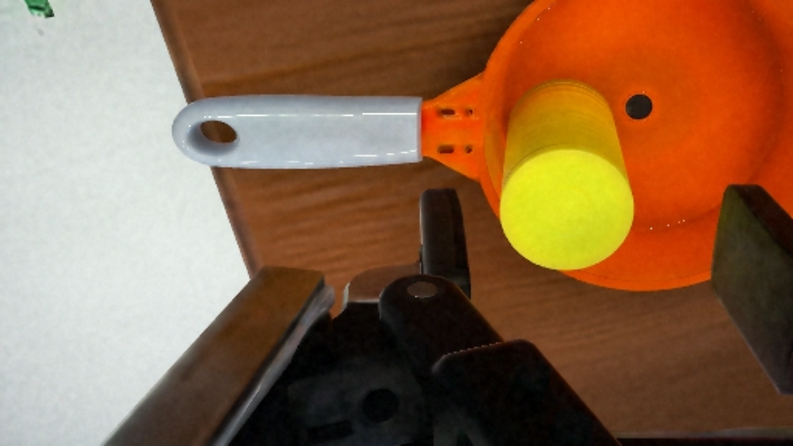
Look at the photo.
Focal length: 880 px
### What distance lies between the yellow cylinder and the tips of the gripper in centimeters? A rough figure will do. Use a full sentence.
The Euclidean distance from the gripper fingertips to the yellow cylinder is 3 cm.

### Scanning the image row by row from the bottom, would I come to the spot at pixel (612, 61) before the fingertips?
No.

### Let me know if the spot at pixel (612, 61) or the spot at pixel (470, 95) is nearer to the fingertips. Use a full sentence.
Between the spot at pixel (470, 95) and the spot at pixel (612, 61), the end-of-arm tool is nearest to the spot at pixel (470, 95).

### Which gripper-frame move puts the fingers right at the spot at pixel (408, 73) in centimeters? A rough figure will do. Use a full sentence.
The TCP reaches the spot at pixel (408, 73) after a tool-frame translation of 3 cm to the left, 1 cm up and 9 cm forward.

